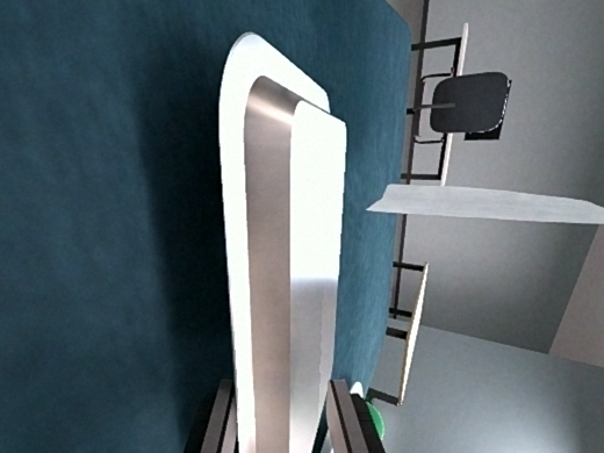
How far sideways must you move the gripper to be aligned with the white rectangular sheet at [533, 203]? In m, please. Right by 0.195 metres.
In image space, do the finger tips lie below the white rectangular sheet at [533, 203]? Yes.
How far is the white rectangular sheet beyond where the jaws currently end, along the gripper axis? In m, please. Roughly 0.135 metres.
